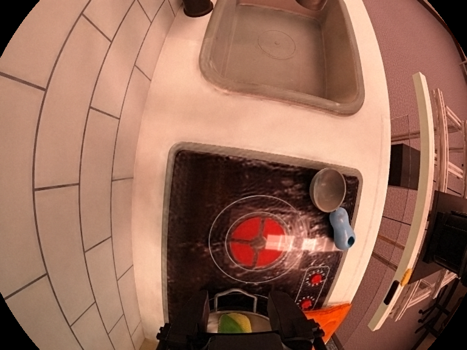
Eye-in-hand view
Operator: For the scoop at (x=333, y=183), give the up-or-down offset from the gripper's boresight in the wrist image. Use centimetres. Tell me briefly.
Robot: You need 8.7 cm up.
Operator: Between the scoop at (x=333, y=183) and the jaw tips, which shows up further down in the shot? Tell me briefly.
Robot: The jaw tips are further down in the shot.
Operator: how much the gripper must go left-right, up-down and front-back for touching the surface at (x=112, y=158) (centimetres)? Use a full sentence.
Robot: The fingertips need to go 10.0 cm left, 10.9 cm up and 1.0 cm forward.
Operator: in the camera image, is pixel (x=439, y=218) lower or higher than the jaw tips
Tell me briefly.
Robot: Pixel (x=439, y=218) is higher in the camera image.
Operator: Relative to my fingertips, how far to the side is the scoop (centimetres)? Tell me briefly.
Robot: Best guess: 8.8 cm right.
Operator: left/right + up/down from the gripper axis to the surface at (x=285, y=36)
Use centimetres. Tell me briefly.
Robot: Shift 7.7 cm right and 30.8 cm up.
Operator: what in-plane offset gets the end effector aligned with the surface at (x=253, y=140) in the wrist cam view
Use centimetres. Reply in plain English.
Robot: 1.3 cm right and 12.6 cm up in the gripper's own frame.
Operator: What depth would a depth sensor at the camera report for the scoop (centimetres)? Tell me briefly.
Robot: I'd say 14.7 cm.
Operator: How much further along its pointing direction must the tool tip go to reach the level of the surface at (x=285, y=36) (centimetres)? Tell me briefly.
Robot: Approx. 11.1 cm.
